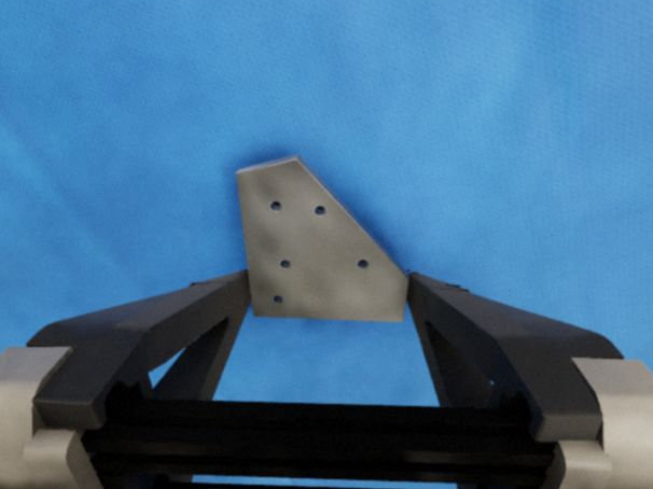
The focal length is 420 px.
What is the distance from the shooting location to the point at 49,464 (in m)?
0.07

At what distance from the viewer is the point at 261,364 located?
0.21 metres

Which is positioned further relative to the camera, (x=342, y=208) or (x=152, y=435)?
(x=342, y=208)

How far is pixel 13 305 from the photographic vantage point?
0.20m

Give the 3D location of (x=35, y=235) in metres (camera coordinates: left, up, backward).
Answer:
(0.120, 0.004, -0.173)

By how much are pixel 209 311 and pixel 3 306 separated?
0.441ft

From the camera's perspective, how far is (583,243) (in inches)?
6.39

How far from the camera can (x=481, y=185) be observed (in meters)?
0.15

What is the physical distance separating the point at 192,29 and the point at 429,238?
4.32 inches

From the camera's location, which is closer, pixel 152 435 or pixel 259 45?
pixel 152 435

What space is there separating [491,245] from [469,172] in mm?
33

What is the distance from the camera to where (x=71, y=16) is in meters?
0.13

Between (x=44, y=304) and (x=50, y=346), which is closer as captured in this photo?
(x=50, y=346)

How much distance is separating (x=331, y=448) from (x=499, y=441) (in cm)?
3.2

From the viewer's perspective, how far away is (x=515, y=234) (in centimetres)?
16.2

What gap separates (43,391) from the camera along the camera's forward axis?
0.08 metres

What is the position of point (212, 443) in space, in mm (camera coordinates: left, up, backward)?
(21, -37, -79)
